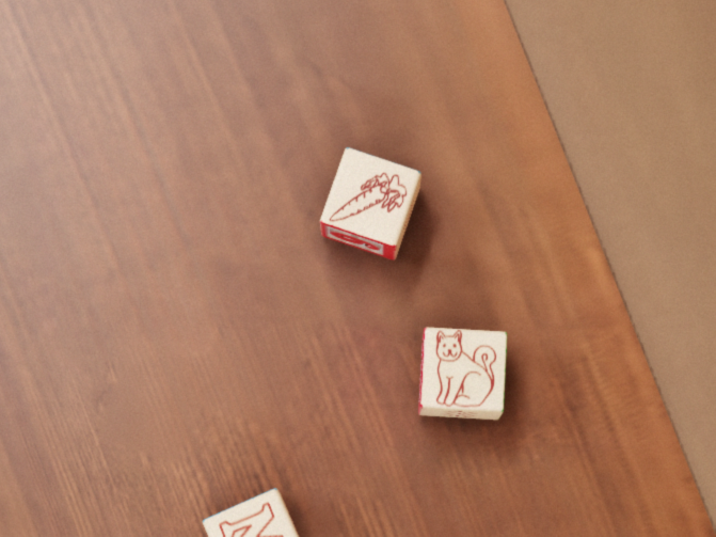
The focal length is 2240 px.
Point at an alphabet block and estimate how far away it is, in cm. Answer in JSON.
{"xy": [448, 365], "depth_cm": 81.3}
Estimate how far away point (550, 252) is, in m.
0.85
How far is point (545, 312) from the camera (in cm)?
84.6
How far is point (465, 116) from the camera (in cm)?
86.0
